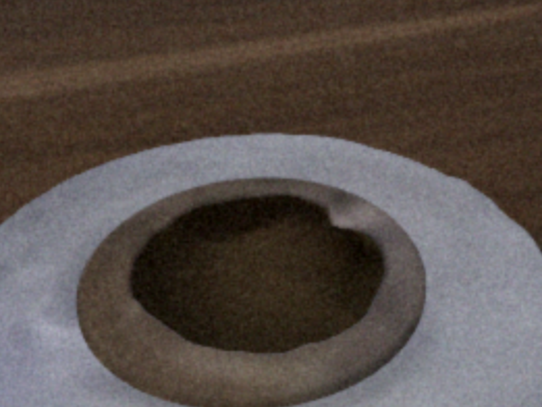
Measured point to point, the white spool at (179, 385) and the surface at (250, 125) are 20.6 cm apart.
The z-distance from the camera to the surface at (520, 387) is 8.9 cm.
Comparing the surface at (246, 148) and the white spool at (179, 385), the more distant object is the surface at (246, 148).
